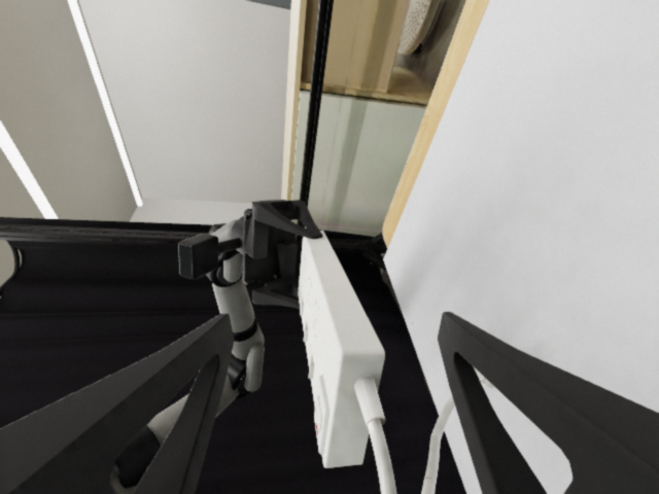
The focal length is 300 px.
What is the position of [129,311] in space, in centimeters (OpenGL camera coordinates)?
(-101.3, -32.6, -151.2)

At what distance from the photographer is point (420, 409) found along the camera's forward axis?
1432 millimetres

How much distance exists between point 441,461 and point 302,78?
1.78m

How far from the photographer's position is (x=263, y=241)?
1.196 feet

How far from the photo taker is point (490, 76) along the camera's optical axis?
1.197 ft

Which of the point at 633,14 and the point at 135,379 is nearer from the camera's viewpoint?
the point at 135,379

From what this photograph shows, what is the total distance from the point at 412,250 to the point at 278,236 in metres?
0.26

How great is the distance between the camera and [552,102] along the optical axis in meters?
0.28

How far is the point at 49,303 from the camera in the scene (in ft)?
4.82

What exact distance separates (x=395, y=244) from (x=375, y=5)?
1.12 meters

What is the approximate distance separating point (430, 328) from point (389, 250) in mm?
210

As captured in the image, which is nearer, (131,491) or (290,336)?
(131,491)

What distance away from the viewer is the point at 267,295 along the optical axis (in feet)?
1.20

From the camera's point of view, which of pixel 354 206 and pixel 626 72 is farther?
pixel 354 206

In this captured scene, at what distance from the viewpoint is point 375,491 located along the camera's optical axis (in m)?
1.14

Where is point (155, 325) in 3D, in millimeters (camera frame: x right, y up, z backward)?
(-852, -387, -1468)

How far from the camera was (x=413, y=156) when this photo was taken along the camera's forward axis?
59.1cm
